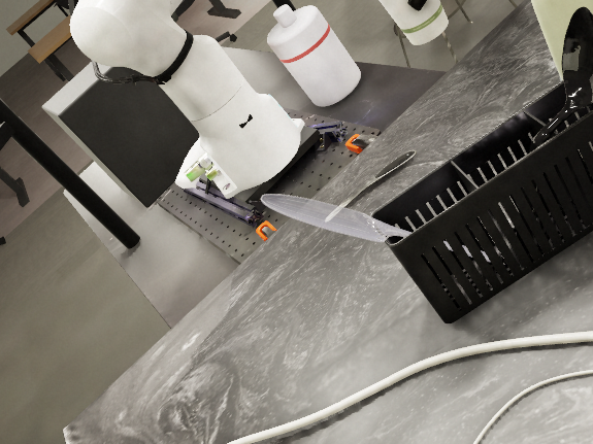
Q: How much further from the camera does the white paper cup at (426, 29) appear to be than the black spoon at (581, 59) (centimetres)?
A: 46.5
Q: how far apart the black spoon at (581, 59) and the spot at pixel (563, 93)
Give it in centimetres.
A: 5.3
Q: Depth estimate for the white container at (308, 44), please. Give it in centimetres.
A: 120.9
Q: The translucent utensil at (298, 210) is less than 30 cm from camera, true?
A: no
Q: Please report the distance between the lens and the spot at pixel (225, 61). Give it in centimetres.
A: 104.7
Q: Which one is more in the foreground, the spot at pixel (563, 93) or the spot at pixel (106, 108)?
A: spot at pixel (563, 93)
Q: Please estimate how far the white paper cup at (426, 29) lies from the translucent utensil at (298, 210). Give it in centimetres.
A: 55.1
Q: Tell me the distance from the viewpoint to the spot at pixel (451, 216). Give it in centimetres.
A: 56.1
